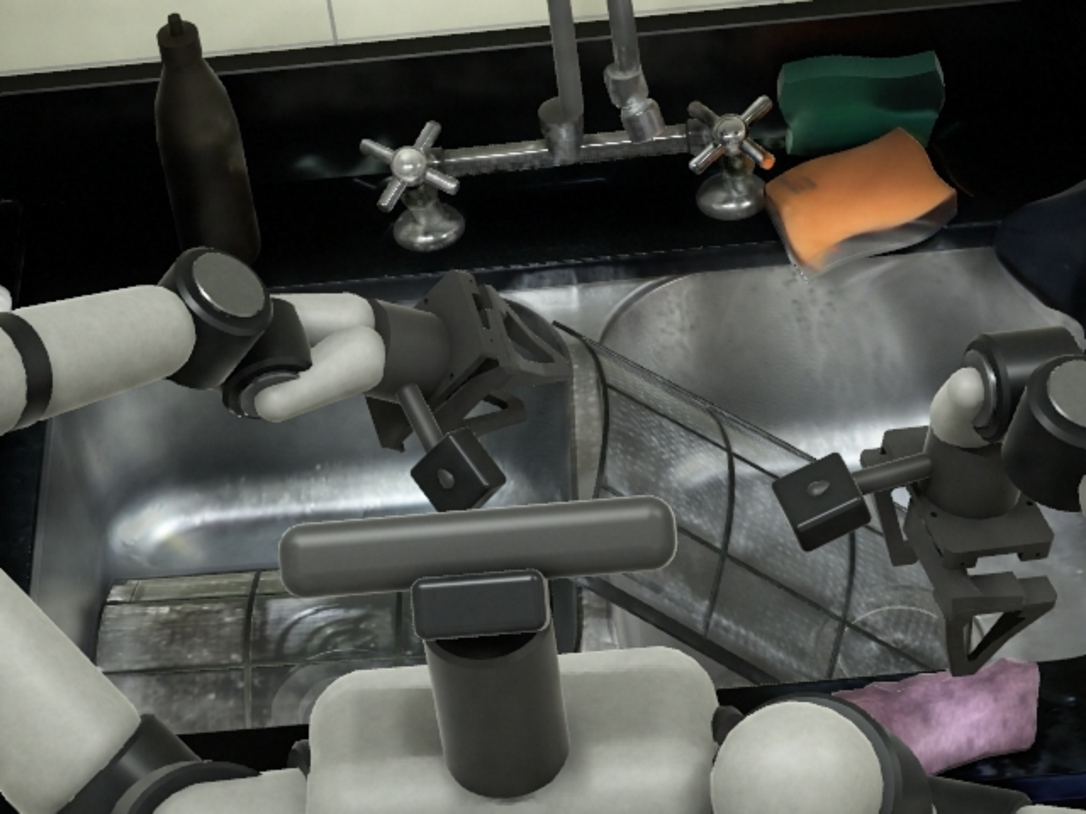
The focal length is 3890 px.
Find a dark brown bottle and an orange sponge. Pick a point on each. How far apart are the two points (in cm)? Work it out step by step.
Dark brown bottle: pixel (199, 200), depth ≈ 255.2 cm
Orange sponge: pixel (832, 192), depth ≈ 257.2 cm
Gap across the image ≈ 41.7 cm
Depth gap = 257.2 - 255.2 = 2.0 cm
Distance = √(gap across the image² + depth gap²) = √(41.7² + 2.0²) = 41.7 cm
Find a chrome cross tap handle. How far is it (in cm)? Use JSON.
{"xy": [403, 165], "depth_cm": 250.5}
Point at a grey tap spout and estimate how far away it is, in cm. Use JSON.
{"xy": [632, 94], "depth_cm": 231.7}
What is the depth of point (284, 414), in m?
2.241
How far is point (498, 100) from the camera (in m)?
2.624
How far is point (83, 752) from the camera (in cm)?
195.0
